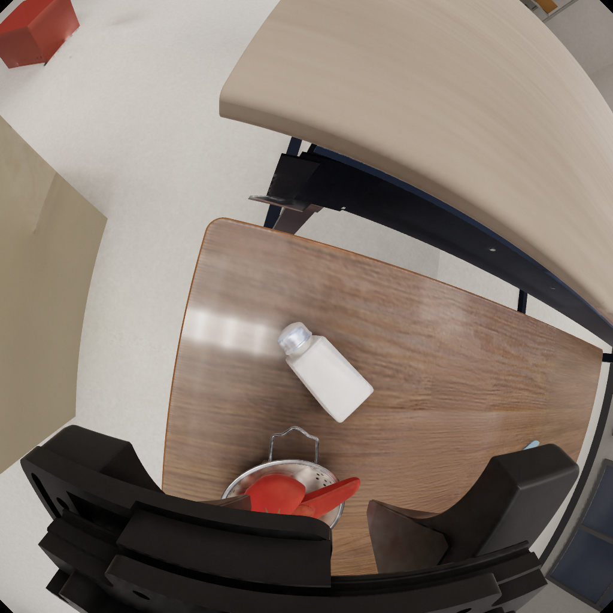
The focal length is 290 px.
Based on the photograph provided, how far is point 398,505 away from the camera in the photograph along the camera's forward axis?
0.253 metres

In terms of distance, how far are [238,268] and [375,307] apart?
0.117 m

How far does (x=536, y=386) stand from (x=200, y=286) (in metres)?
0.440

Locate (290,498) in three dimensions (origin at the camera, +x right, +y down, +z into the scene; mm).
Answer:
(-11, 138, 178)

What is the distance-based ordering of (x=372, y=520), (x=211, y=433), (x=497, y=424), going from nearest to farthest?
(x=372, y=520), (x=211, y=433), (x=497, y=424)

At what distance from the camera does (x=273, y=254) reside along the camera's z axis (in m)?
0.223

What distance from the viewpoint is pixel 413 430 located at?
10.06 inches

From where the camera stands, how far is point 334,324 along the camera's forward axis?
235 millimetres

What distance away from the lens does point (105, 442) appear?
0.146 ft

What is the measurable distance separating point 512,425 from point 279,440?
0.313m

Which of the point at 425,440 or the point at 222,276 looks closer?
the point at 222,276

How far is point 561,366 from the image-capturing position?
0.338 metres

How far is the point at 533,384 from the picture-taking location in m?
0.313

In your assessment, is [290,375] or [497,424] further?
[497,424]

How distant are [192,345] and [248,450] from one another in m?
0.097

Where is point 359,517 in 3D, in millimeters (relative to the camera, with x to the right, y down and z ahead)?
(54, 215, 241)

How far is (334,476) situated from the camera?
0.196 m
